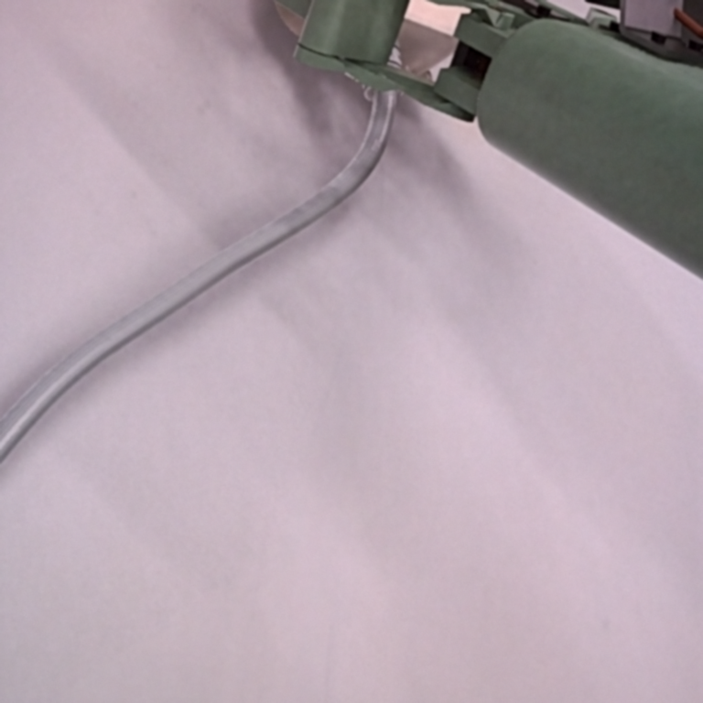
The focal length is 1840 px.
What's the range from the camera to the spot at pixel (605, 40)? Estimated at 512 mm.
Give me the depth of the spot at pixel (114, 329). The camera is 496 mm from the spot at pixel (114, 329).
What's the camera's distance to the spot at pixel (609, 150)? Estimated at 482 mm.
